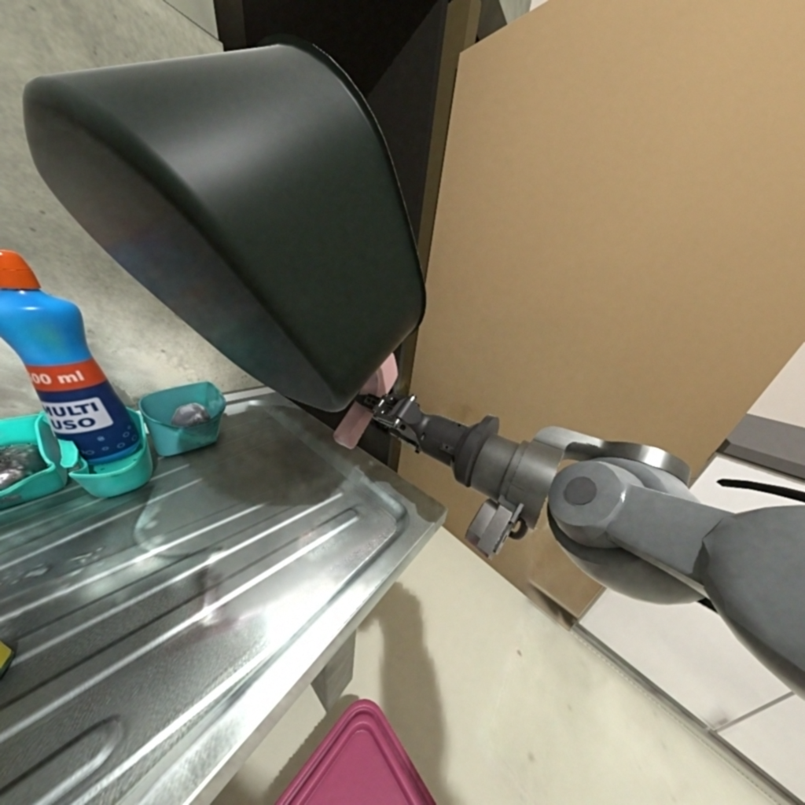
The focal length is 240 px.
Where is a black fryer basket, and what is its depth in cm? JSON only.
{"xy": [295, 224], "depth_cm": 12.1}
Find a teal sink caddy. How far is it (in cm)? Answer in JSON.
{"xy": [177, 439], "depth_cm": 38.5}
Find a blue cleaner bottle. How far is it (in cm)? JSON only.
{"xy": [38, 328], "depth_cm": 26.1}
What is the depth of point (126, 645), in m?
0.189
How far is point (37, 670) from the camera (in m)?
0.173
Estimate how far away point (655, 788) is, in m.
0.636
